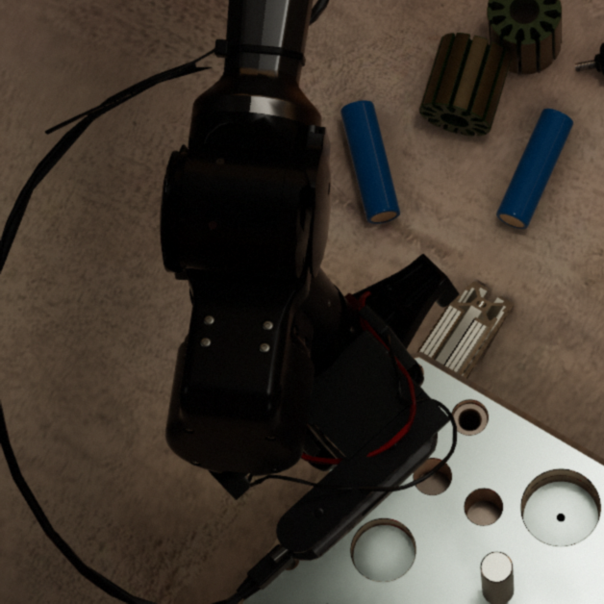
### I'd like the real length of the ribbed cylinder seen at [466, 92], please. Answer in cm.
6

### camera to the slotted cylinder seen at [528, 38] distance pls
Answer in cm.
202

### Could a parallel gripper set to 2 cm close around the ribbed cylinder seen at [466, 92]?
No.

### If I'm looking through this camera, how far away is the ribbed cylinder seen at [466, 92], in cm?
201

